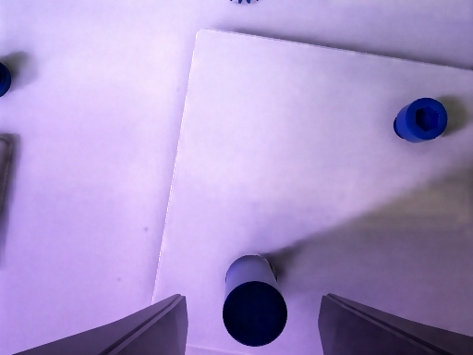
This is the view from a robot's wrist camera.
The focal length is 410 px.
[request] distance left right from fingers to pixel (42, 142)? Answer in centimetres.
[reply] 7.6cm to the left.
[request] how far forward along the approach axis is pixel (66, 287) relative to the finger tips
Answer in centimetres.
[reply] 3.2cm.
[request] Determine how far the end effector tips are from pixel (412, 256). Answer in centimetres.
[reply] 6.2cm.
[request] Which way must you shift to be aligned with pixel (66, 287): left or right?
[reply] Left.
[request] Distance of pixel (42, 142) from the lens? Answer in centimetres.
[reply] 15.0cm.
